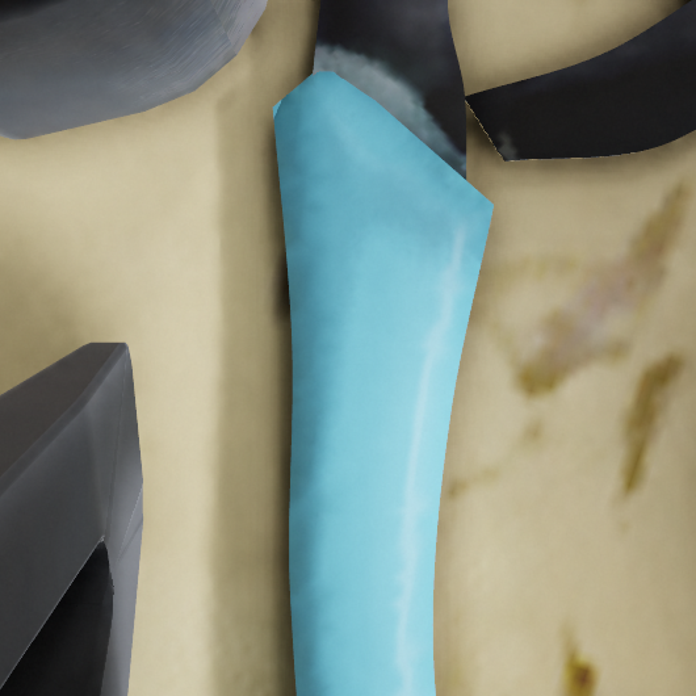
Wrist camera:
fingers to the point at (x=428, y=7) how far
roughly 55 millimetres
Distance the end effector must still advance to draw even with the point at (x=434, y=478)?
Roughly 30 millimetres.
